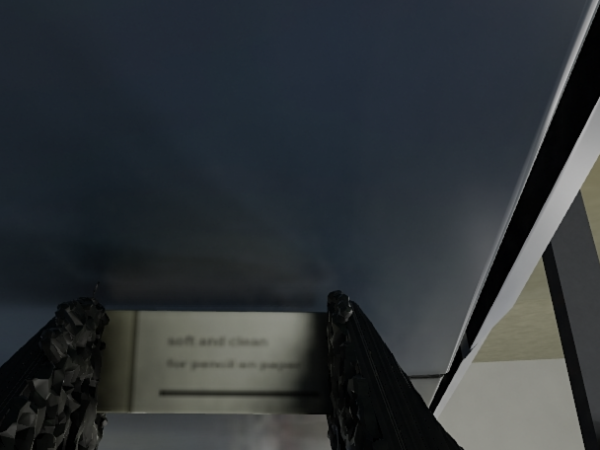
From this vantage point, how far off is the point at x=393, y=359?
7.8 cm
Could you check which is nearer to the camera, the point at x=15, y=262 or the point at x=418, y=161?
the point at x=418, y=161
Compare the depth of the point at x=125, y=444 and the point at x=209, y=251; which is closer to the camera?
the point at x=209, y=251
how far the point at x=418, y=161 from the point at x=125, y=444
33.7 cm
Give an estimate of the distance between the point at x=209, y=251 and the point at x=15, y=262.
3.1 cm
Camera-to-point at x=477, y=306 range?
15.3 cm
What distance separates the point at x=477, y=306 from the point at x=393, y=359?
8.1 cm
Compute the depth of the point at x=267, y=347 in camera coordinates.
9.8 cm
